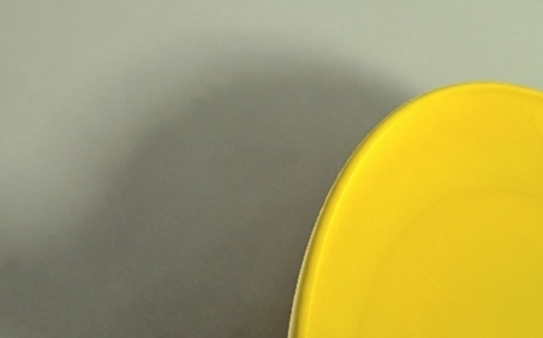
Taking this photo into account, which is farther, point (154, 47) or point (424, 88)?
point (424, 88)

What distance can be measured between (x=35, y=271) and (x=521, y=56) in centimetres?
24.5

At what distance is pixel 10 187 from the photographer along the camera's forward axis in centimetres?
17.4

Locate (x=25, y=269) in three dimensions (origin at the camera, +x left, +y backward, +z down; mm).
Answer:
(58, -166, 24)

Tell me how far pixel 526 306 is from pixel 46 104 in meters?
0.139

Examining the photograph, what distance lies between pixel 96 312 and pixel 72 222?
24 millimetres

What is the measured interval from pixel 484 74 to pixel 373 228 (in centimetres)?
16.6

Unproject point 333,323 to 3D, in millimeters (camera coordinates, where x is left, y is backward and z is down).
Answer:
(-13, -139, 32)

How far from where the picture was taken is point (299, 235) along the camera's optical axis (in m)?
0.208

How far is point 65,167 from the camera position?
7.21 inches

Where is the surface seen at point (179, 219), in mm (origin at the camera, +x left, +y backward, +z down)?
(25, -192, 14)

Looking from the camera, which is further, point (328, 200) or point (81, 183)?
point (81, 183)

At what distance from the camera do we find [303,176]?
0.220m

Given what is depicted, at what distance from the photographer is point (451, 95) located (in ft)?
0.562

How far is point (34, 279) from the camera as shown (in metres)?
0.166

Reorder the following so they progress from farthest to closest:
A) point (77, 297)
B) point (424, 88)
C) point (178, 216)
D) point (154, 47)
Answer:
1. point (424, 88)
2. point (154, 47)
3. point (178, 216)
4. point (77, 297)

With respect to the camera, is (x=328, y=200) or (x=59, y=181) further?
(x=59, y=181)

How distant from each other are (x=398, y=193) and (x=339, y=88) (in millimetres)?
88

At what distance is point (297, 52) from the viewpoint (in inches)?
9.66

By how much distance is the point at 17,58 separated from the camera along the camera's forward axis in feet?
0.628

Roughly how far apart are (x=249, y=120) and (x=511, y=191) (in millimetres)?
84

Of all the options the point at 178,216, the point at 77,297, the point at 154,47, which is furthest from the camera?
the point at 154,47

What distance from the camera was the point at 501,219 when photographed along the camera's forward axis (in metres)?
0.186
